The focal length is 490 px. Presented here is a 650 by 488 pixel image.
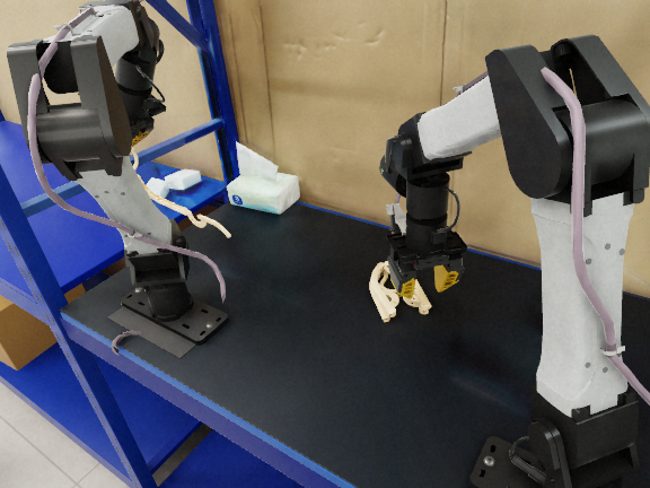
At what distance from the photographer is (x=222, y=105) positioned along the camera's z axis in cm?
106.4

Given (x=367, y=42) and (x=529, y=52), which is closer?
(x=529, y=52)

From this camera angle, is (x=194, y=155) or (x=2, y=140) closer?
(x=194, y=155)

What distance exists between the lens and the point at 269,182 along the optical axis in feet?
3.52

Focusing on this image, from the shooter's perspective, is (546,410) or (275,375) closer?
(546,410)

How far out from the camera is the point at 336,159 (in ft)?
3.37

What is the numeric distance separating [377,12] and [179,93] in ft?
1.83

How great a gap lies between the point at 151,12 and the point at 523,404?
42.60 inches

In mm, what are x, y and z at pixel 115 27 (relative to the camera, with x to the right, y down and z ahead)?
(-265, -274, 626)

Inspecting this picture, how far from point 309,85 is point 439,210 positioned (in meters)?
0.47

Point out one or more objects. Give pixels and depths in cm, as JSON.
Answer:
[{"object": "tissue pack", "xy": [275, 194], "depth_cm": 104.1}, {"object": "white block", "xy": [193, 176], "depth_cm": 122.6}, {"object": "beige folding hanger", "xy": [378, 288], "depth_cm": 80.4}]

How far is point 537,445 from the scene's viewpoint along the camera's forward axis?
1.503 ft

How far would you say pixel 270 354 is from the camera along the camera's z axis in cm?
72.8

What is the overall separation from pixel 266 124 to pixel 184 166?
0.34 m

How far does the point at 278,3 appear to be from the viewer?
95.7 cm

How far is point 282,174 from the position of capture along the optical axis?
1101mm

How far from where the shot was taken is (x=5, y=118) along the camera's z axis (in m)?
1.80

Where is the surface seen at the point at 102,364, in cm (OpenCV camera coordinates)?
(-70.8, 38.2, 156.8)
